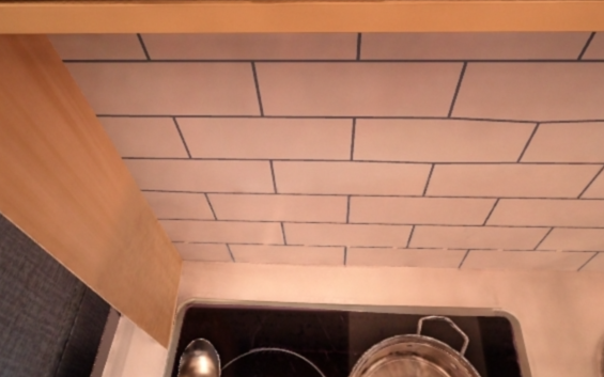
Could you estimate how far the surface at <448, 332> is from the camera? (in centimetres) I'd say 34.3 centimetres.
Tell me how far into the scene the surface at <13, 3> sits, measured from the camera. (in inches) I'd estimate 4.7 inches.
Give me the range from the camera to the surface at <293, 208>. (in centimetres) I'd estimate 31.4 centimetres.
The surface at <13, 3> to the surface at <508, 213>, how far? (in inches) Just about 11.6 inches.
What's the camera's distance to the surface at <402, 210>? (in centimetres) Roughly 30.8 centimetres.
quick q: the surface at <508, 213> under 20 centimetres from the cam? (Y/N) N
